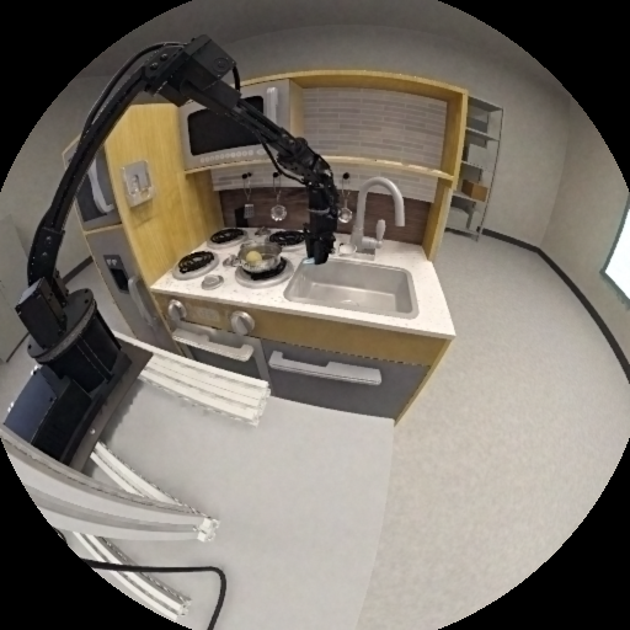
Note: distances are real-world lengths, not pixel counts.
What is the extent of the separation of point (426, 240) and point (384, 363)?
0.385 m

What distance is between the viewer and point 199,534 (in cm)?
9.6

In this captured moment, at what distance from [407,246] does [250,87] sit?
0.600 m

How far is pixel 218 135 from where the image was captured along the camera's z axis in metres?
0.420

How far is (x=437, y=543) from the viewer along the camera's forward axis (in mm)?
438

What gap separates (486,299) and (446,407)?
3.567 feet

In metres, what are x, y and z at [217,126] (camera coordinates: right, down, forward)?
(-0.239, -0.462, 0.402)

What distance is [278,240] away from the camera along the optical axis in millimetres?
604

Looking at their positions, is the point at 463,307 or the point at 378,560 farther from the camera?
the point at 463,307

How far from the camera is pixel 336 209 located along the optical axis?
389 mm

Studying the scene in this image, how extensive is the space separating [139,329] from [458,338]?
1.541 meters

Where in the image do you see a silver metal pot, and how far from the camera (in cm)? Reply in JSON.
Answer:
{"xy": [268, 262], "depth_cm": 46.3}

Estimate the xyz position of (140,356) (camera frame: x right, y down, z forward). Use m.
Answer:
(-0.197, 0.047, 0.210)

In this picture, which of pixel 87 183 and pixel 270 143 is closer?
pixel 270 143

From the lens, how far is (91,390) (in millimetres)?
148

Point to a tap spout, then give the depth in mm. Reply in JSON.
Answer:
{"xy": [364, 187], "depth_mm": 450}

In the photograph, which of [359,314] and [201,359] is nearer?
[359,314]

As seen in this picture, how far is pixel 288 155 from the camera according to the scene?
0.274 meters

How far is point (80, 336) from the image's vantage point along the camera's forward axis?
0.424 ft
